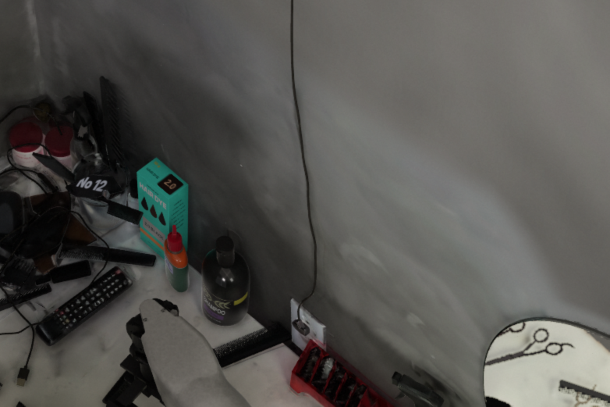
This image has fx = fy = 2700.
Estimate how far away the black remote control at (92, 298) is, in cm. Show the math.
Actual span ≈ 17.9 cm
Opposite edges: (40, 338), (125, 274)
Apparent span = √((125 − 40)² + (338 − 274)²) = 106 px
Depth = focal length × actual span ÷ apparent span = 2700 × 17.9 ÷ 106 = 455.9 cm
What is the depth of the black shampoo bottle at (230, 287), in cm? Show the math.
Actual span ≈ 7.9 cm
Opposite edges: (202, 287), (249, 287)
Apparent span = 249 − 202 = 47 px
Depth = focal length × actual span ÷ apparent span = 2700 × 7.9 ÷ 47 = 453.8 cm
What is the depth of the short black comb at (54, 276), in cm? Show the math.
Actual span ≈ 9.3 cm
Opposite edges: (35, 281), (90, 267)
Apparent span = √((90 − 35)² + (281 − 267)²) = 57 px
Depth = focal length × actual span ÷ apparent span = 2700 × 9.3 ÷ 57 = 440.5 cm
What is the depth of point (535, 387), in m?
3.783
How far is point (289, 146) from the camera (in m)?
3.913
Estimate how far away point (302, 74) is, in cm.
374.4
